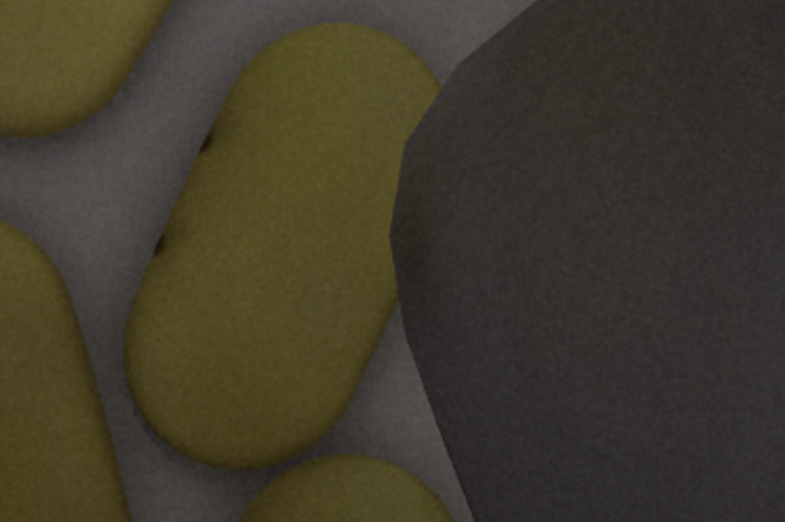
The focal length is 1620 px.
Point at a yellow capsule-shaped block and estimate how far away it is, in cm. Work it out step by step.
Pixel: (226, 341)
Endpoints: (194, 459), (384, 32)
Span in the image = √((384 − 194)² + (459 − 32)²) = 467 px
Physical span ≈ 8.1 cm
Distance from the camera = focal length × physical span / span in the image = 1620 × 8.1 / 467 = 28.1 cm
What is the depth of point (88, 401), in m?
0.277
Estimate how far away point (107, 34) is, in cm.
28.3
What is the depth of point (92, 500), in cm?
27.2
